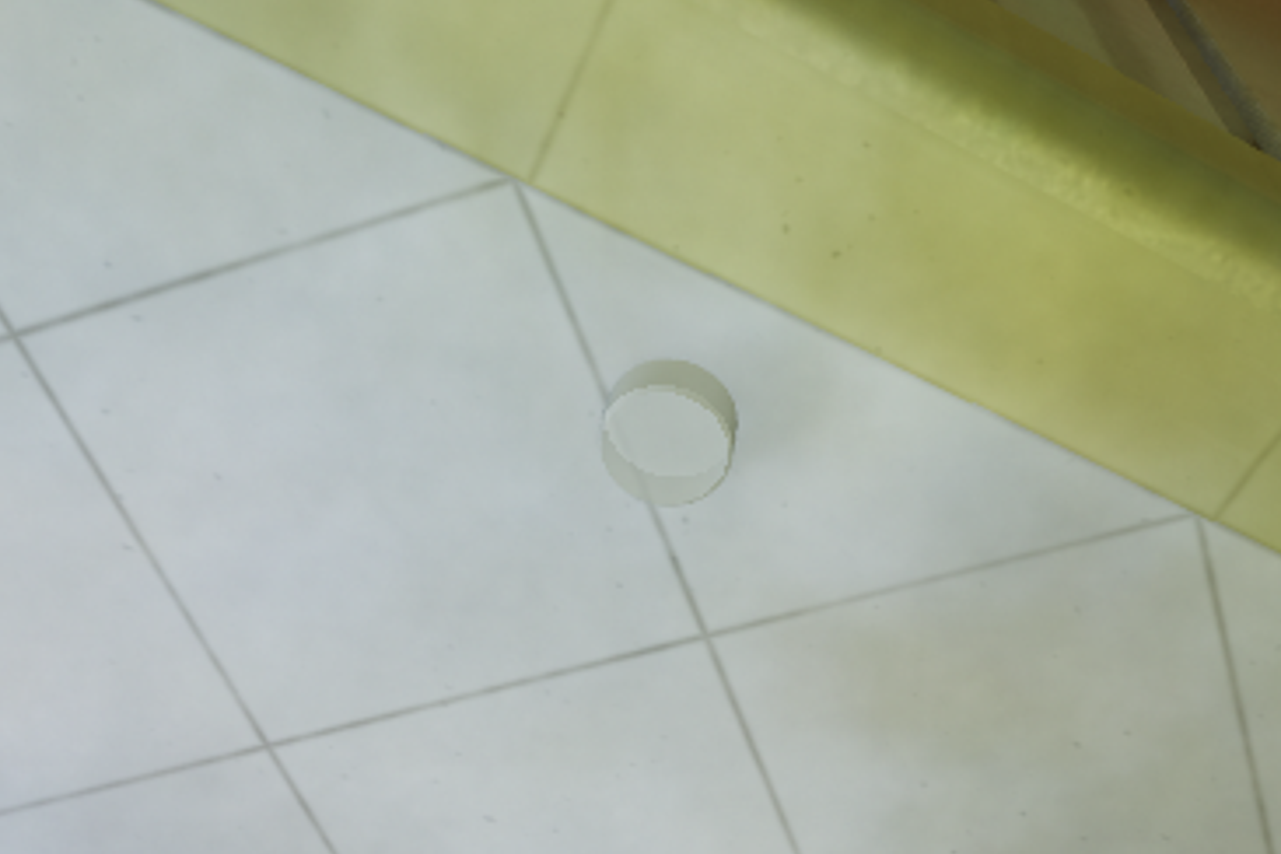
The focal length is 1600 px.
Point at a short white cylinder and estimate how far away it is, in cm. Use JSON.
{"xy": [677, 456], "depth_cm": 31.5}
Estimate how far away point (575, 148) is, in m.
0.30
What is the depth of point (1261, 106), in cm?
60.6
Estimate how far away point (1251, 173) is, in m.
0.32
